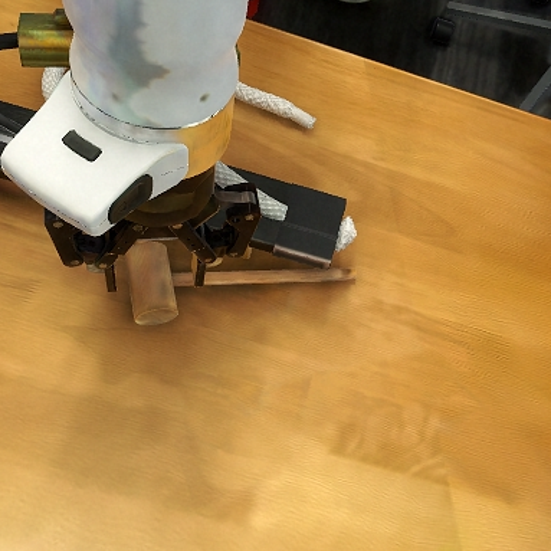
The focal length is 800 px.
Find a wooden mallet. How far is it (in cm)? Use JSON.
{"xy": [143, 278], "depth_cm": 63.9}
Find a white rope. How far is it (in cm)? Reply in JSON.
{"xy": [252, 94], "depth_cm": 78.5}
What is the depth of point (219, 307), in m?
0.68
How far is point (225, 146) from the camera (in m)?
0.46
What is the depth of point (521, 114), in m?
0.89
